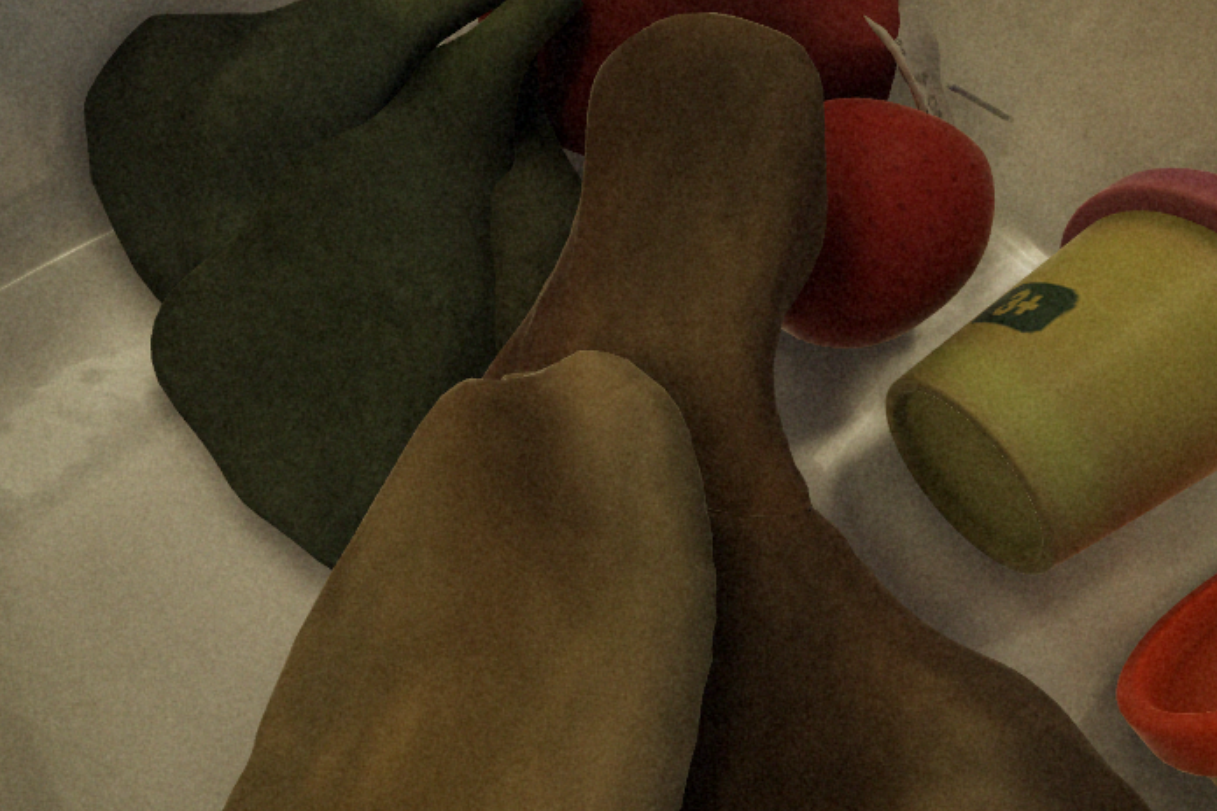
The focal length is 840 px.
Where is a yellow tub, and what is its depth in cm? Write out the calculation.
Location: (1067, 372)
Opposite edges: (1032, 271), (1168, 499)
Size in pixels = sqrt((1168 - 1032)**2 + (499 - 271)**2) = 265 px
True size ~ 4.1 cm
Distance = focal length * true size / size in pixels = 840 * 4.1 / 265 = 13.0 cm
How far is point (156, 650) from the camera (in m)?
0.143
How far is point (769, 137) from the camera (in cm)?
10.5
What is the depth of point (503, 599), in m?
0.074
